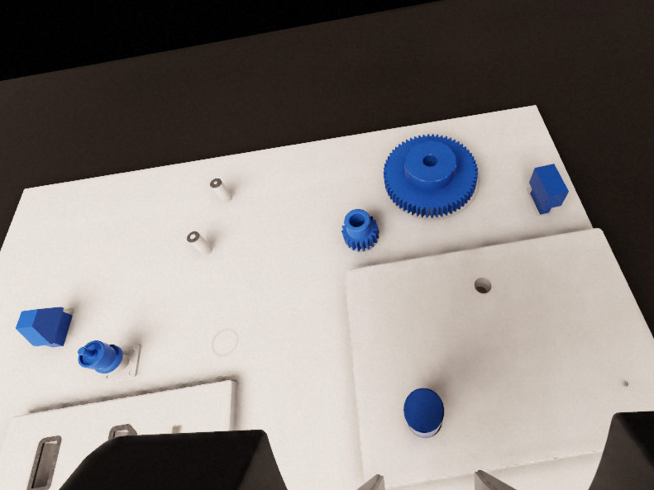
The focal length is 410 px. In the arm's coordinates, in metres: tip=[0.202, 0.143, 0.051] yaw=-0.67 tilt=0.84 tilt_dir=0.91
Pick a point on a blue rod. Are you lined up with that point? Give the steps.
Blue rod: pixel (425, 408)
Where the gripper would land if lowered vertically: (428, 477)
Error right in the image ≈ 0.001 m
Error up in the image ≈ 0.024 m
Image right, in the arm's axes = (cos(yaw), sin(yaw)) = (cos(-0.67), sin(-0.67)) = (0.784, -0.621)
Image up, in the arm's axes = (-sin(yaw), cos(yaw)) = (0.621, 0.784)
Move = error right × image right + error up × image up = 0.001 × (0.784, -0.621) + 0.024 × (0.621, 0.784) = (0.016, 0.018) m
New position = tip + move = (0.202, 0.143) + (0.016, 0.018) = (0.218, 0.161) m
Length of the move = √(0.016² + 0.018²) = 0.024 m
Lined up (within 0.02 m)? 0.024 ≥ 0.02, so no
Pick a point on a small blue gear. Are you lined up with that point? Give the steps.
Small blue gear: pixel (356, 229)
Where the gripper would land if lowered vertically: (428, 477)
Error right in the image ≈ -0.031 m
Error up in the image ≈ 0.122 m
Image right, in the arm's axes = (cos(yaw), sin(yaw)) = (cos(-0.67), sin(-0.67)) = (0.784, -0.621)
Image up, in the arm's axes = (-sin(yaw), cos(yaw)) = (0.621, 0.784)
Move = error right × image right + error up × image up = -0.031 × (0.784, -0.621) + 0.122 × (0.621, 0.784) = (0.051, 0.115) m
New position = tip + move = (0.202, 0.143) + (0.051, 0.115) = (0.253, 0.258) m
Length of the move = √(0.051² + 0.115²) = 0.126 m
Lined up (within 0.02 m)? 0.126 ≥ 0.02, so no
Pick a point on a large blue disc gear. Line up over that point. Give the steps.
Large blue disc gear: pixel (442, 171)
Where the gripper would land if lowered vertically: (428, 477)
Error right in the image ≈ 0.023 m
Error up in the image ≈ 0.160 m
Image right, in the arm's axes = (cos(yaw), sin(yaw)) = (cos(-0.67), sin(-0.67)) = (0.784, -0.621)
Image up, in the arm's axes = (-sin(yaw), cos(yaw)) = (0.621, 0.784)
Move = error right × image right + error up × image up = 0.023 × (0.784, -0.621) + 0.160 × (0.621, 0.784) = (0.117, 0.111) m
New position = tip + move = (0.202, 0.143) + (0.117, 0.111) = (0.319, 0.254) m
Length of the move = √(0.117² + 0.111²) = 0.161 m
Lined up before moving (within 0.02 m)? 0.161 ≥ 0.02, so no
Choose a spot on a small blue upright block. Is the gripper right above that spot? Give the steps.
Small blue upright block: pixel (37, 325)
Where the gripper would land if lowered vertically: (428, 477)
Error right in the image ≈ -0.205 m
Error up in the image ≈ 0.076 m
Image right, in the arm's axes = (cos(yaw), sin(yaw)) = (cos(-0.67), sin(-0.67)) = (0.784, -0.621)
Image up, in the arm's axes = (-sin(yaw), cos(yaw)) = (0.621, 0.784)
Move = error right × image right + error up × image up = -0.205 × (0.784, -0.621) + 0.076 × (0.621, 0.784) = (-0.114, 0.187) m
New position = tip + move = (0.202, 0.143) + (-0.114, 0.187) = (0.088, 0.330) m
Length of the move = √((-0.114)² + 0.187²) = 0.219 m
Lined up (within 0.02 m)? 0.219 ≥ 0.02, so no
